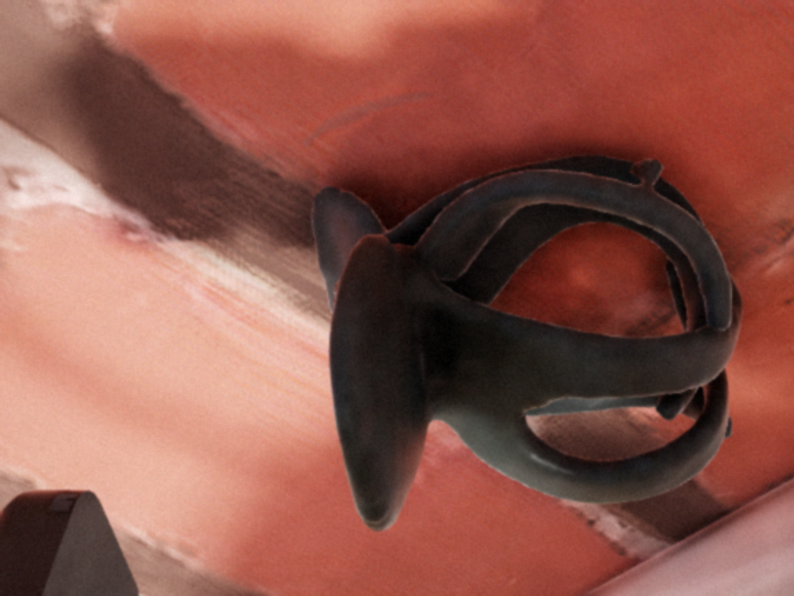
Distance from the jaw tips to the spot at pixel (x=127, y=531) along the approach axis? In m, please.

~0.043 m

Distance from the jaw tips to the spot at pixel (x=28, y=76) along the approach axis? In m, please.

~0.044 m

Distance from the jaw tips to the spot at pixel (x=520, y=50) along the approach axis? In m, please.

~0.044 m

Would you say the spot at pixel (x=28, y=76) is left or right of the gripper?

Left

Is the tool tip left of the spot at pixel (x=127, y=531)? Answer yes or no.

No

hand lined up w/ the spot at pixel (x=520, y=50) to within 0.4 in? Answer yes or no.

No

